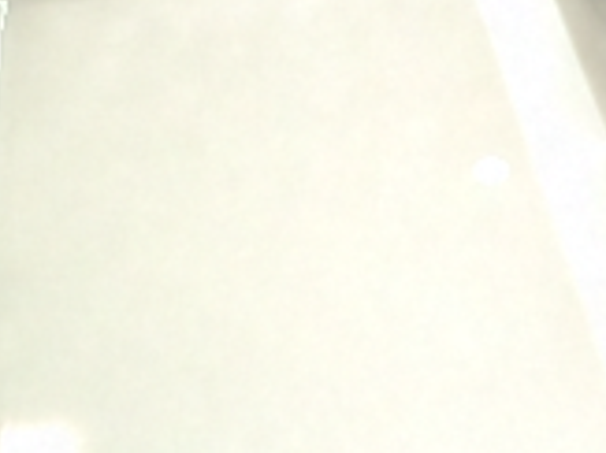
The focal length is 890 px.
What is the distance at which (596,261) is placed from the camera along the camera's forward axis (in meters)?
0.120

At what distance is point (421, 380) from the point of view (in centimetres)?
11.3

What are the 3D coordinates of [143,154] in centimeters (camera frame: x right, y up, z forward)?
(-2.3, 1.1, 14.7)

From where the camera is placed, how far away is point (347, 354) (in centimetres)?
11.8

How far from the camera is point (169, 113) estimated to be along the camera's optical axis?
15.2 centimetres

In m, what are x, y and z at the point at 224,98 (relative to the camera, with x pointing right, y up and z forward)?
(-0.012, 0.020, 0.152)

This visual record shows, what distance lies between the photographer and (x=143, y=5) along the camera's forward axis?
0.169 metres

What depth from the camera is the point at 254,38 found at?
0.160m

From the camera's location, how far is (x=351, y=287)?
124mm

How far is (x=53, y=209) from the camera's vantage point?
0.142 m

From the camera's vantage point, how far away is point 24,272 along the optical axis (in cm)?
13.5

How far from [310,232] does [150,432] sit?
0.036 m

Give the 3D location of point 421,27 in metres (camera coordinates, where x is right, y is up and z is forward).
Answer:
(0.021, 0.034, 0.156)

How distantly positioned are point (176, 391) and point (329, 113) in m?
0.052
